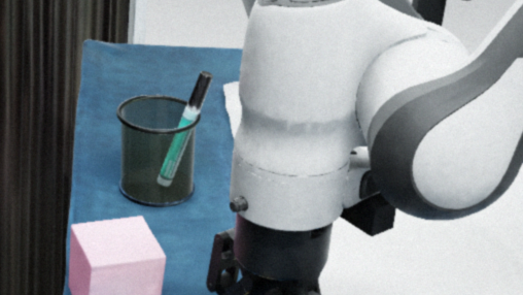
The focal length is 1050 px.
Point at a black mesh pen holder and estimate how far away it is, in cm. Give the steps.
Location: (157, 132)
Edge pixels: (158, 95), (158, 207)
Size in pixels = 207 - 95 = 112 px
Real size ≈ 12.8 cm
Depth = focal length * real size / size in pixels = 1050 * 12.8 / 112 = 120.0 cm
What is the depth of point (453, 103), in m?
0.659
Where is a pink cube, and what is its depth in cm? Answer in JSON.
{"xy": [109, 293], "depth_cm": 93.6}
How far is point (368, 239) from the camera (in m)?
1.124
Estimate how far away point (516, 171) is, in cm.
69.2
